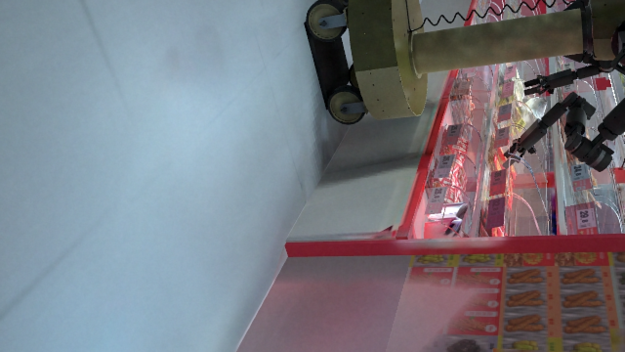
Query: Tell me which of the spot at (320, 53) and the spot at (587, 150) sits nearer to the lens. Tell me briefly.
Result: Looks like the spot at (587, 150).
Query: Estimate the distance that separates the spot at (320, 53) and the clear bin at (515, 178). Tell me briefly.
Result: Close to 88 cm.
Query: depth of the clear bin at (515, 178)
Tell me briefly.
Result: 223 cm from the camera.
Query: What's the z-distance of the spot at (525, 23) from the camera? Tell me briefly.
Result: Estimated at 215 cm.
